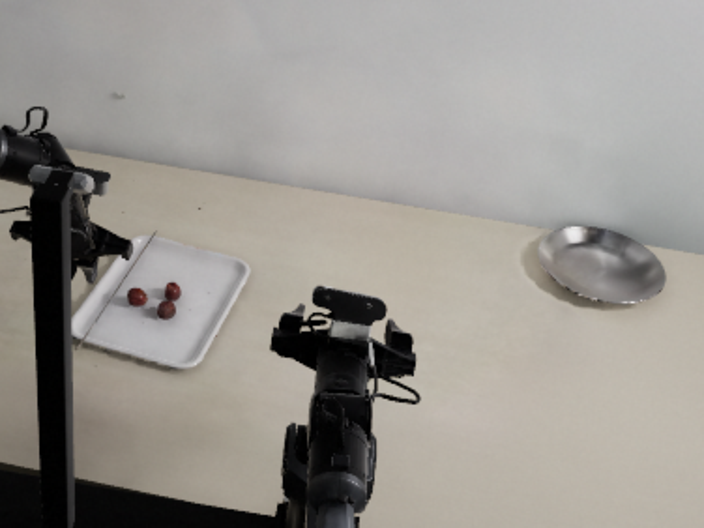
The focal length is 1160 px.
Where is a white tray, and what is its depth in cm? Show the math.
Location: (167, 263)
Opposite edges: (99, 282), (224, 319)
Size in pixels = sqrt((224 - 99)^2 + (319 - 282)^2) = 130 px
Real size: about 19.4 cm
Depth = focal length * real size / size in pixels = 1160 * 19.4 / 130 = 173.1 cm
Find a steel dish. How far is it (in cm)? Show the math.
Location: (572, 261)
Opposite edges: (537, 249), (666, 281)
Size in pixels = sqrt((666 - 537)^2 + (281 - 249)^2) = 133 px
Real size: about 19.8 cm
Depth = focal length * real size / size in pixels = 1160 * 19.8 / 133 = 172.7 cm
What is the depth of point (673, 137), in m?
1.77
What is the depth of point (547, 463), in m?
1.46
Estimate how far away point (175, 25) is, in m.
1.83
